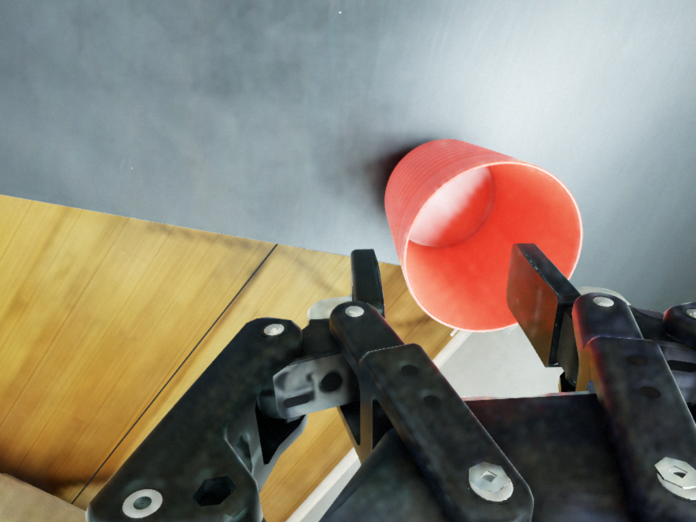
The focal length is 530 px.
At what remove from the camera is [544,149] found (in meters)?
0.291

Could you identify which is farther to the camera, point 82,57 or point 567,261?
point 82,57

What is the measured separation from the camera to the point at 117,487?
7.6 centimetres

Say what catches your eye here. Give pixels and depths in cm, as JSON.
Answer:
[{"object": "red plastic cup", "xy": [463, 250], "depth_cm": 29.5}]

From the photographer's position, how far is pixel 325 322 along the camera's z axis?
5.01 inches

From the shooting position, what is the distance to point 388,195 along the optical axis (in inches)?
10.65

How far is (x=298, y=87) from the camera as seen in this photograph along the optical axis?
26.5 centimetres

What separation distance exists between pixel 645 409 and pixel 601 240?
26.0 centimetres

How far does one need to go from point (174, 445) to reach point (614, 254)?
30.7cm

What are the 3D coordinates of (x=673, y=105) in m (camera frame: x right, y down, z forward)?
(0.177, -0.085, 0.289)

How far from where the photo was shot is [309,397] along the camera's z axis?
11.9 centimetres

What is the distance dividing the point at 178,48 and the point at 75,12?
46 mm

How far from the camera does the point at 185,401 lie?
94mm

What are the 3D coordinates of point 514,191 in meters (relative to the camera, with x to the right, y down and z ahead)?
(0.085, -0.035, 0.268)

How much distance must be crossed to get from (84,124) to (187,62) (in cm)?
6.0

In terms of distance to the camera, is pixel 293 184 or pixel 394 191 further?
pixel 293 184

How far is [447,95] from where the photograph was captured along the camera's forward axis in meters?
0.274

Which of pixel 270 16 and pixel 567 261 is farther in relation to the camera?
pixel 270 16
